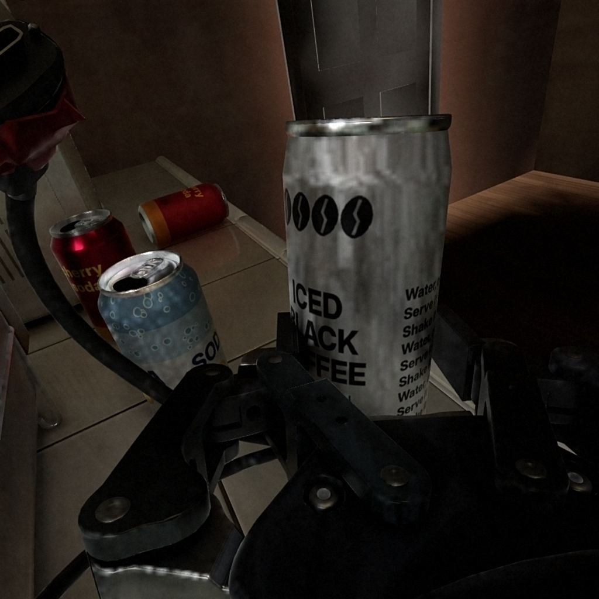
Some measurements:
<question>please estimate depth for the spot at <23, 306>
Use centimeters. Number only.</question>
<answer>44.3</answer>
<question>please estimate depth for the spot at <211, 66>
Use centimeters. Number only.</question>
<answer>171.9</answer>
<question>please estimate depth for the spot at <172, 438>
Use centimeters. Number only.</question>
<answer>8.7</answer>
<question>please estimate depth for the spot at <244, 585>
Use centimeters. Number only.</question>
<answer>6.2</answer>
